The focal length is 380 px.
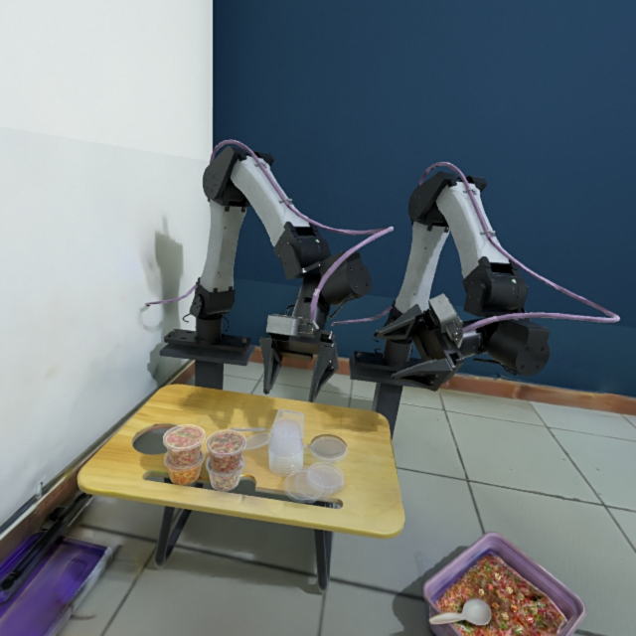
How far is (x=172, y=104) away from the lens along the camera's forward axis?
90.7 cm

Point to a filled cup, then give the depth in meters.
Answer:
(233, 446), 0.505 meters

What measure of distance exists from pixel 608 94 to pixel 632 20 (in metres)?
0.163

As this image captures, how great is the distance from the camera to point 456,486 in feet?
2.866

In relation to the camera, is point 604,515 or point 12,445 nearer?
point 12,445

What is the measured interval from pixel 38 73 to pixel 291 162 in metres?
0.674

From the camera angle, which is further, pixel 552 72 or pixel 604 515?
pixel 552 72

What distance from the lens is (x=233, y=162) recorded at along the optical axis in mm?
677

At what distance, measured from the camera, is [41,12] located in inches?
21.64

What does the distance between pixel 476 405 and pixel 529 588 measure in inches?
26.07

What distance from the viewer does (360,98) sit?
1.059m

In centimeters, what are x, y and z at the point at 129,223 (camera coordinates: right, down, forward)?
(-40.7, -20.5, 81.4)

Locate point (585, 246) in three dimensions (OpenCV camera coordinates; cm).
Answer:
(79.4, -21.1, 111.6)

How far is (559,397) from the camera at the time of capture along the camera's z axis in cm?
126.9

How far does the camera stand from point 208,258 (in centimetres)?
82.5

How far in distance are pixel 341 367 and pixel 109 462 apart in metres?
0.875

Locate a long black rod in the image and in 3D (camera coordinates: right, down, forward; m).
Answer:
(83, 499), at (-0.442, 0.342, 0.711)

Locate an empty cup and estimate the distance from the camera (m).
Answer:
(286, 417), 0.541 m

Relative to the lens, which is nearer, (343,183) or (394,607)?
(394,607)

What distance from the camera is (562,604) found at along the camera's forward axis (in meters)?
0.583
